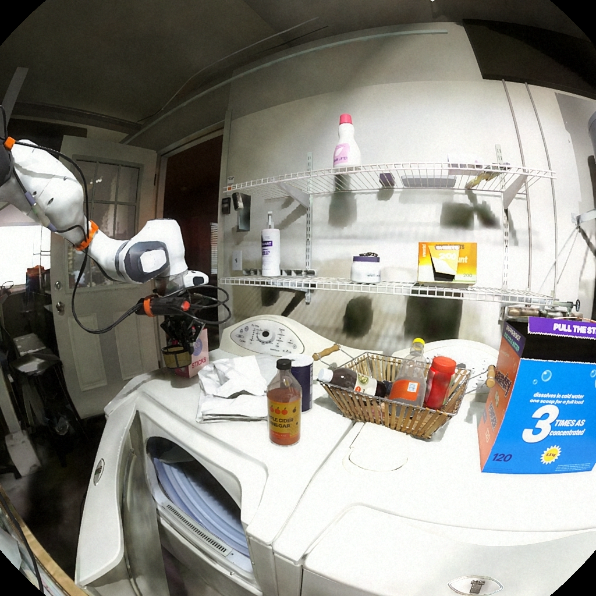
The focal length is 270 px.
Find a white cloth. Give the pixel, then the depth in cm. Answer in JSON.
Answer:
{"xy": [238, 376], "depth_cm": 66.8}

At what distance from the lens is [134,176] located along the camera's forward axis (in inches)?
64.50

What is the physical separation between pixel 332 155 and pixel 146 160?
1525 mm

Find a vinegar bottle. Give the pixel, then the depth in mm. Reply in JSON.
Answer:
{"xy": [283, 434], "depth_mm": 491}

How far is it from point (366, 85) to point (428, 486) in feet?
4.884

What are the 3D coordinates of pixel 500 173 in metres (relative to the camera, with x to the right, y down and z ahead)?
(0.640, -0.395, 0.617)

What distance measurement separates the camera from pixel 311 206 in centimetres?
118.6

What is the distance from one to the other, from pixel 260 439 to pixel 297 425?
0.097 m

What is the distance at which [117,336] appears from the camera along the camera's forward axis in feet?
5.523

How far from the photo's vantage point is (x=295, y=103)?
115.9 centimetres

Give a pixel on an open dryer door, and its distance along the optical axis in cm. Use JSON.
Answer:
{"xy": [116, 518], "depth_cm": 25.8}

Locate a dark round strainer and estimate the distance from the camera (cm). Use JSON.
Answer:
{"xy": [173, 353], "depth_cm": 63.9}

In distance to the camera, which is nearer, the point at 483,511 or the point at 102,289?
the point at 483,511

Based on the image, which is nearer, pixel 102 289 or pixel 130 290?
pixel 102 289

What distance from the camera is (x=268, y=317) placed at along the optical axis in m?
1.050

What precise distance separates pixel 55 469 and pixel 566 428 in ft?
7.824

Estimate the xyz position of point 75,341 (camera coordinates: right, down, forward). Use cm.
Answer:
(-153.4, 30.0, 139.8)

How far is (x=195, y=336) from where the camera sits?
2.105 ft

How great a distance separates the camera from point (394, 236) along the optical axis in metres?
1.044

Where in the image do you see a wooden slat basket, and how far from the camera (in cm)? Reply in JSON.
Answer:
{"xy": [432, 419], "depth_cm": 43.5}

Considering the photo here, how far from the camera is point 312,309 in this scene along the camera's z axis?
1.259 metres
